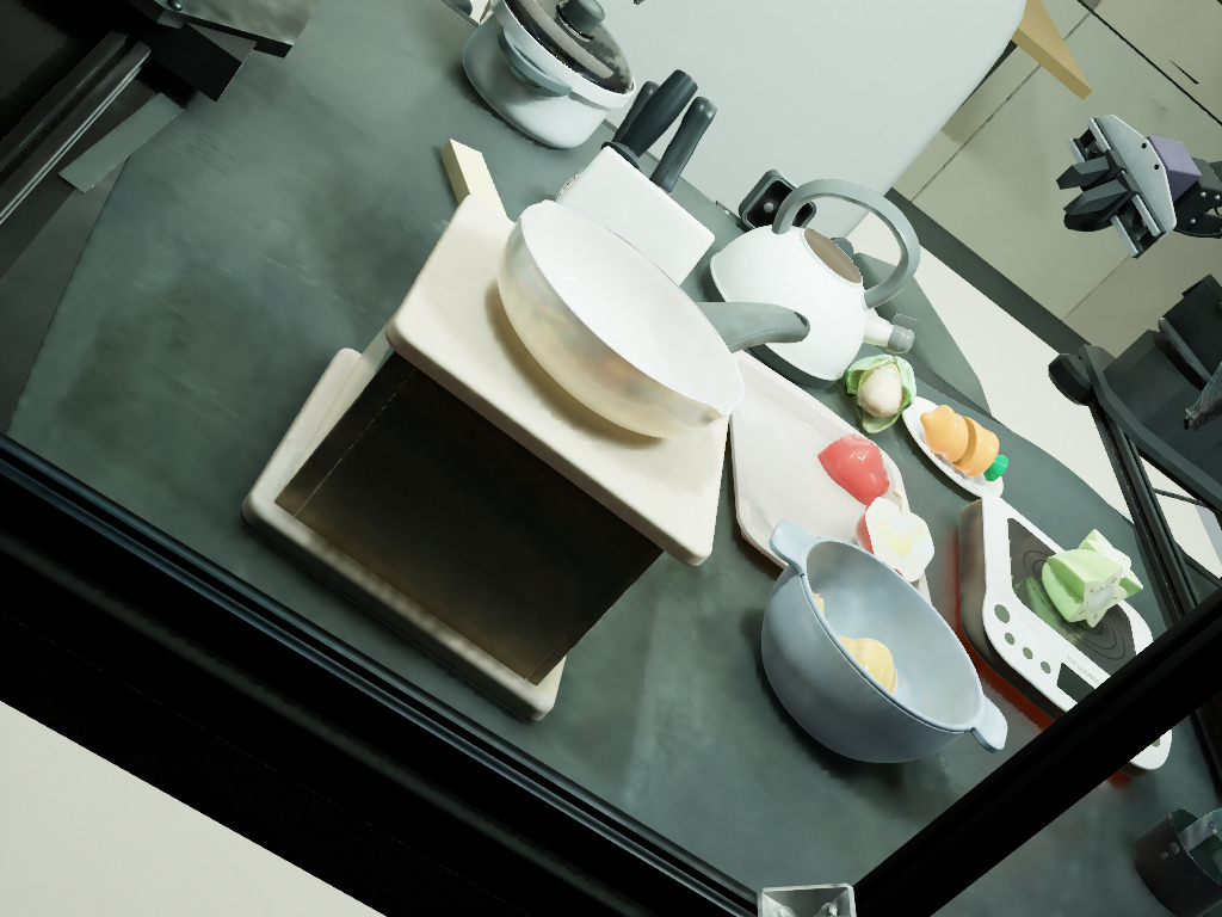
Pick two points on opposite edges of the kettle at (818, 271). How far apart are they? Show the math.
Physical size ≈ 11.3 cm
Endpoints: (774, 218), (877, 344)
Size in the image = √((877 - 774)² + (344 - 218)²) = 163 px
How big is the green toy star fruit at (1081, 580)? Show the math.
Physical size ≈ 4.6 cm
Endpoints: (1057, 554), (1107, 608)
Size in the image = √((1107 - 1057)² + (608 - 554)²) = 74 px
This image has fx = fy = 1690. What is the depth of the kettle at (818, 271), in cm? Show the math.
Depth = focal length × physical size / size in the image = 1690 × 11.3 / 163 = 117.2 cm
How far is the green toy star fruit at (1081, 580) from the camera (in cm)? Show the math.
Depth = focal length × physical size / size in the image = 1690 × 4.6 / 74 = 105.1 cm
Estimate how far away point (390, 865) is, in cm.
68.0
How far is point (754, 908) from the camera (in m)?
0.676
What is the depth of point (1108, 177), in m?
1.336
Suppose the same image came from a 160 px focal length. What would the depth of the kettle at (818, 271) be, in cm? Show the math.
Depth = focal length × physical size / size in the image = 160 × 11.3 / 163 = 11.1 cm
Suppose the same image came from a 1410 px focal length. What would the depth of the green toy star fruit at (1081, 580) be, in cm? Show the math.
Depth = focal length × physical size / size in the image = 1410 × 4.6 / 74 = 87.6 cm
